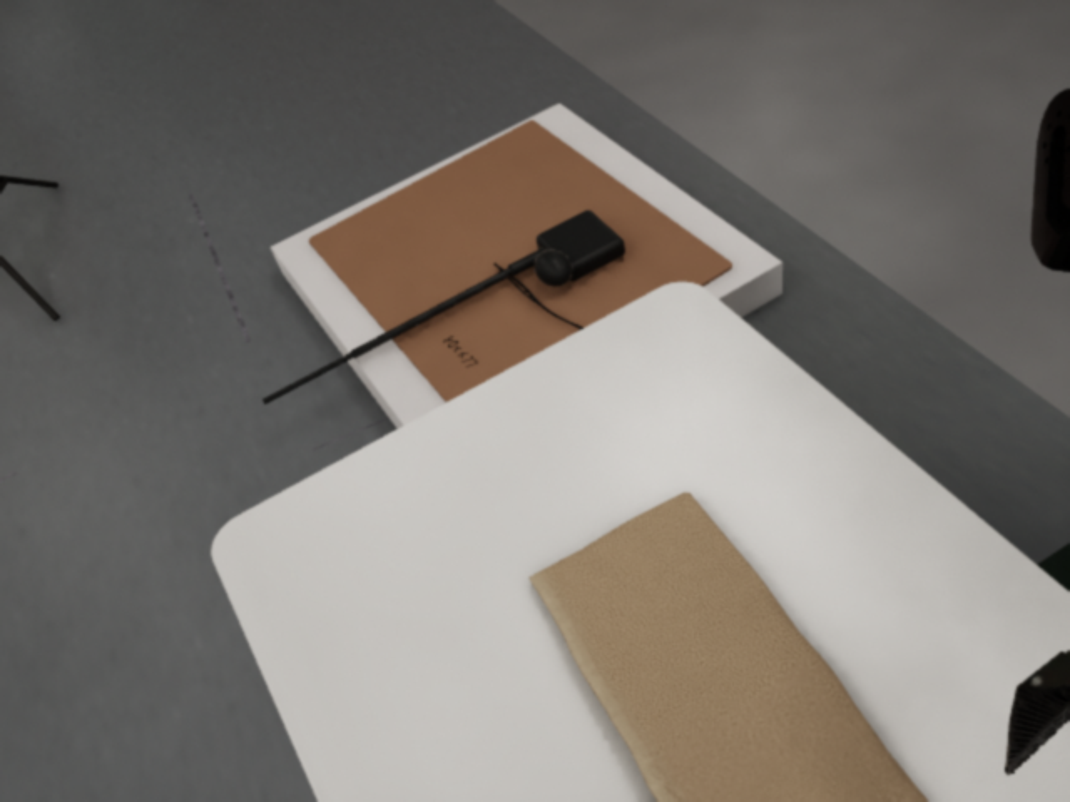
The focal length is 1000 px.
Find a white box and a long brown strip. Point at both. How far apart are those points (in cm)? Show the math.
White box: pixel (335, 301), depth ≈ 229.3 cm
Long brown strip: pixel (699, 674), depth ≈ 80.0 cm
Offset across the image ≈ 74.1 cm
Depth offset = 229.3 - 80.0 = 149.3 cm
Straight-line distance = sqrt(offset across the image^2 + depth offset^2) = sqrt(74.1^2 + 149.3^2) = 166.7 cm
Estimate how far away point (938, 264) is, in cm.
217.4
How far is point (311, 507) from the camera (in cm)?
100.4
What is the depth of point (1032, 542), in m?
1.704
